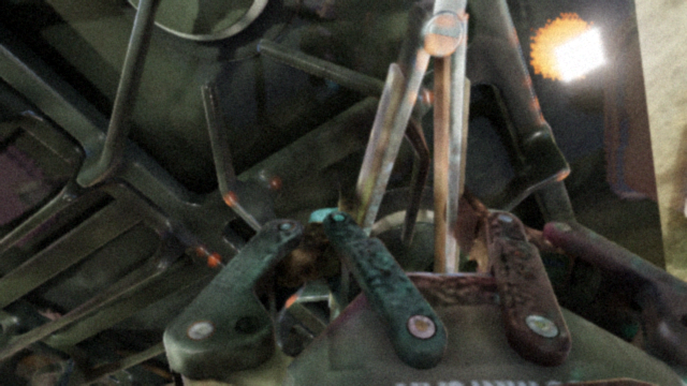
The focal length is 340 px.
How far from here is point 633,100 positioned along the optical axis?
21.1 cm

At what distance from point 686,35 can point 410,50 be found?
0.189 m

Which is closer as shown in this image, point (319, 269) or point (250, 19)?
point (319, 269)

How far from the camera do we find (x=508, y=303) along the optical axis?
0.081 m

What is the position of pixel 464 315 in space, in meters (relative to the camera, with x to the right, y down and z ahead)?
(0.030, 0.030, 0.084)

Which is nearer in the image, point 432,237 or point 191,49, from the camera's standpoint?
point 191,49

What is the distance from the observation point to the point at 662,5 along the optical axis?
0.185 meters

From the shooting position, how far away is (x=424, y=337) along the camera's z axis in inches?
2.76

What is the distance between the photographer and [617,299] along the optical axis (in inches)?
4.12

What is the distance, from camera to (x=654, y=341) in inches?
3.26

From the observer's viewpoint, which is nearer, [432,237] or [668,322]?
[668,322]

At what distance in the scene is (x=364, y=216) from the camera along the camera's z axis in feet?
0.506

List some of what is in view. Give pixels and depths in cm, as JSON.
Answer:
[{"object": "black stove grate", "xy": [297, 160], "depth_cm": 20.3}]

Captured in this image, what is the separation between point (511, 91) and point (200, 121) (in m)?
0.182

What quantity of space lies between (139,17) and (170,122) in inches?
3.71

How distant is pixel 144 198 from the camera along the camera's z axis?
0.721ft

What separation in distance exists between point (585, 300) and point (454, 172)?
6.3 cm

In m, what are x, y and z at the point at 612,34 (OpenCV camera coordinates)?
(0.148, -0.087, 0.189)
